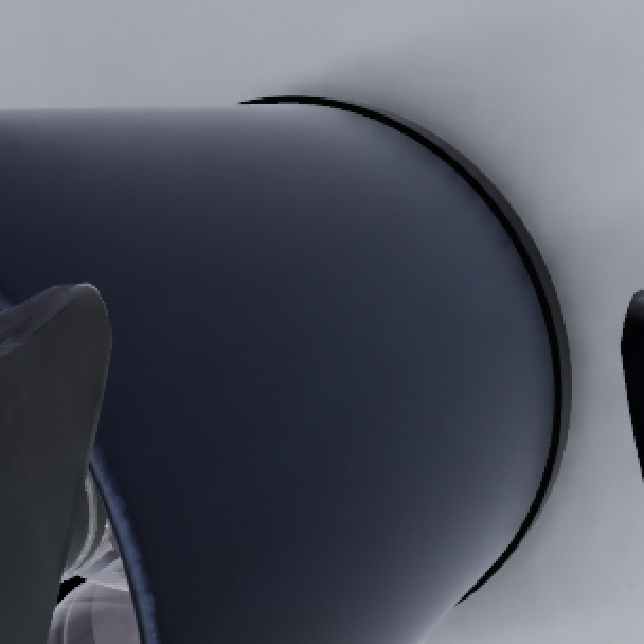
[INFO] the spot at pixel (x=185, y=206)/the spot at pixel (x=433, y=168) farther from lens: The spot at pixel (x=433, y=168).
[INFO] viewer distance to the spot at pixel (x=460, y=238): 0.385 metres.
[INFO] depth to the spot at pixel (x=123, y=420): 0.217 metres.
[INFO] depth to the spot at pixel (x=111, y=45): 0.511 metres.
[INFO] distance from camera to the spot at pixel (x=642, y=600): 0.438 metres.
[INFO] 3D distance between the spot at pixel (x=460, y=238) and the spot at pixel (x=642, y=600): 0.169 metres.
